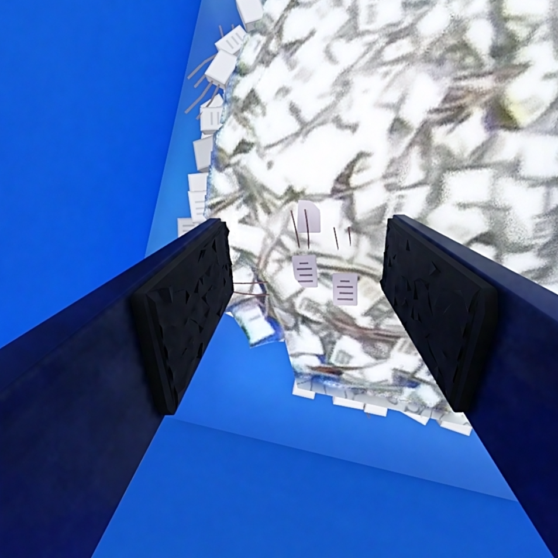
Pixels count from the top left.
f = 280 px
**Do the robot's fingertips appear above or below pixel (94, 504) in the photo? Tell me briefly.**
In the photo, the robot's fingertips are above pixel (94, 504).

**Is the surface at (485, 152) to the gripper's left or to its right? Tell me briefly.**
Right, as far as I can tell.

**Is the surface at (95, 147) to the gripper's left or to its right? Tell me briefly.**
Left, as far as I can tell.

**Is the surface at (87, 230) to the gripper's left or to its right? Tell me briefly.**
Left, as far as I can tell.

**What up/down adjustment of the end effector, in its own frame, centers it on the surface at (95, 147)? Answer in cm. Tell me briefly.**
Move the gripper 3.4 cm up.

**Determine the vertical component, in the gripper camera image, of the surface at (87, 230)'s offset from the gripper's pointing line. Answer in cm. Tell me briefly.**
It's 0.5 cm up.

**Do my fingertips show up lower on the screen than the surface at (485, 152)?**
Yes.

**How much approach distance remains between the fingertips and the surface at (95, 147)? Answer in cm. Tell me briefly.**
1.9 cm from the fingertips.

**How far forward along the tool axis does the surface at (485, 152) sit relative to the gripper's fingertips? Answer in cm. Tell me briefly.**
About 3.0 cm along the axis.

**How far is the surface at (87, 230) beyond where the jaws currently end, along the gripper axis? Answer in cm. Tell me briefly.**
Still 1.3 cm.

